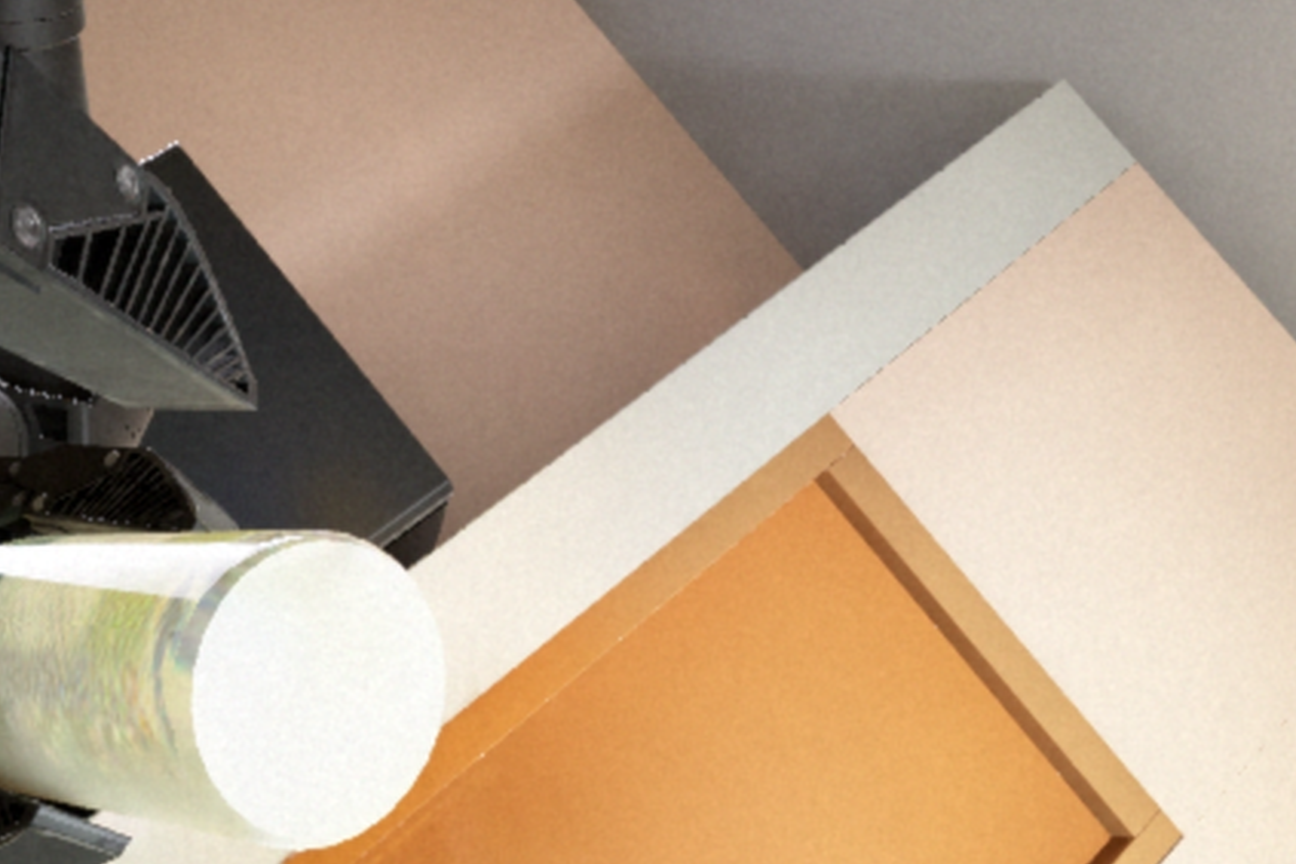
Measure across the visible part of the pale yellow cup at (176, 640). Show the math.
Actual span ≈ 5.4 cm
Edges: (176, 533), (176, 827)
Apparent span = 827 − 533 = 294 px
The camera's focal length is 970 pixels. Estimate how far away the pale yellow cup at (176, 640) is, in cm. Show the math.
Distance = focal length × actual span ÷ apparent span = 970 × 5.4 ÷ 294 = 17.8 cm
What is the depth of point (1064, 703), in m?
1.14
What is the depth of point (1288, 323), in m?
1.30
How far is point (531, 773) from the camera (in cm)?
105.2
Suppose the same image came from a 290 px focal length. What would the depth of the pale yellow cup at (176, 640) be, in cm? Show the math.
Distance = focal length × actual span ÷ apparent span = 290 × 5.4 ÷ 294 = 5.3 cm
